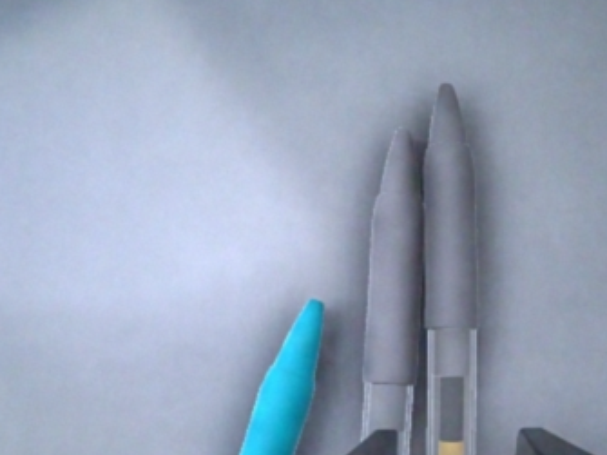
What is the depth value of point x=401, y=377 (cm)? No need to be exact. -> 12 cm
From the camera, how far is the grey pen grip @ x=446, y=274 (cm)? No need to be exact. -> 12 cm
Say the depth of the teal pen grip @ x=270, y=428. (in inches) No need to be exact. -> 5 in
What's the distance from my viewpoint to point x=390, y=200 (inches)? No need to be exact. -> 5 in
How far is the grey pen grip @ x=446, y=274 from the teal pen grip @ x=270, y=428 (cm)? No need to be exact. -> 5 cm
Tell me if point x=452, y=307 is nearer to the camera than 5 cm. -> No
